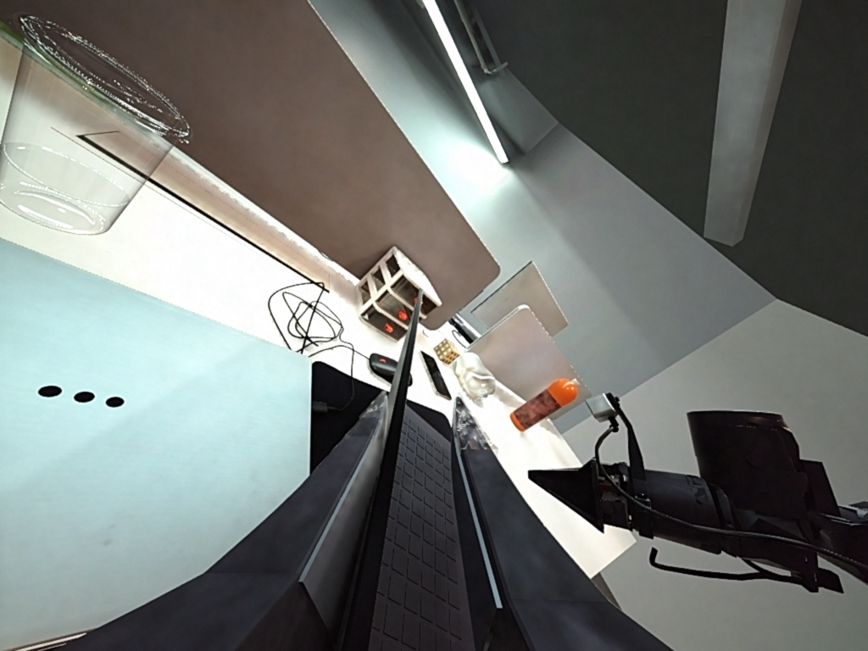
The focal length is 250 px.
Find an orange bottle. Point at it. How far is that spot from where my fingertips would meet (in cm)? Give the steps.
Where the fingertips would meet: at (419, 410), depth: about 9.9 cm
Orange bottle: at (557, 393), depth: about 97.6 cm
Forward = object depth - fingertip depth = 97.6 - 9.9 = 87.7 cm
Right of the fingertips: about 47.9 cm
Down from the fingertips: about 22.9 cm
Total distance = sqrt(forward^2 + right^2 + down^2) = sqrt(87.7^2 + 47.9^2 + 22.9^2) = 102.5 cm
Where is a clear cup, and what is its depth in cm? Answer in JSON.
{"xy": [61, 147], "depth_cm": 20.4}
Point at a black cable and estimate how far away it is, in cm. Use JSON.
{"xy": [321, 410], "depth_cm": 31.8}
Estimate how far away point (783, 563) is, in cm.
18.9
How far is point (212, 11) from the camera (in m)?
0.38
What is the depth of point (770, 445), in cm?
20.8
